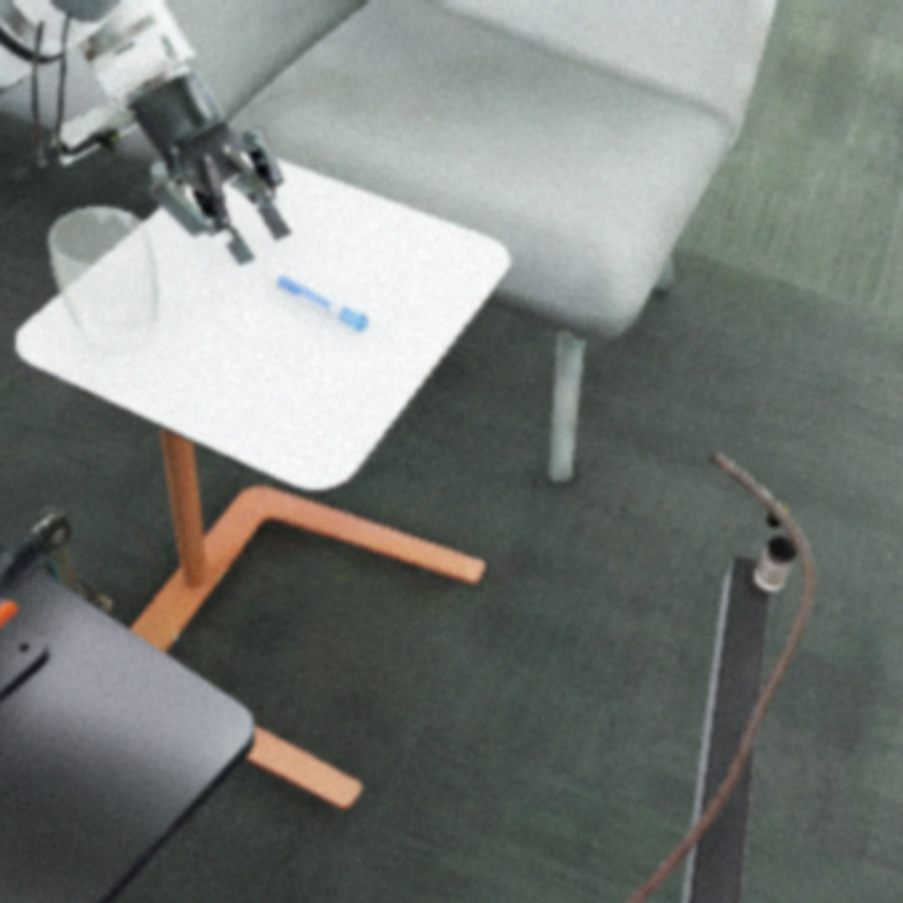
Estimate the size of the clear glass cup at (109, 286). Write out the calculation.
True span ≈ 12.5 cm
Opposite edges: (90, 209), (124, 346)
Span in pixels = sqrt((124 - 90)^2 + (346 - 209)^2) = 141 px
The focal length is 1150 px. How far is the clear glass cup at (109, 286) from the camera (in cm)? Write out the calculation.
Depth = focal length * true span / span in pixels = 1150 * 12.5 / 141 = 102.0 cm
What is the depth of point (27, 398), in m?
1.84
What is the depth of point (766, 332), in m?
2.26
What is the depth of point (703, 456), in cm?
201.7
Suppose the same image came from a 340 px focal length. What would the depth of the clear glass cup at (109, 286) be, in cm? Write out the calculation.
Depth = focal length * true span / span in pixels = 340 * 12.5 / 141 = 30.1 cm
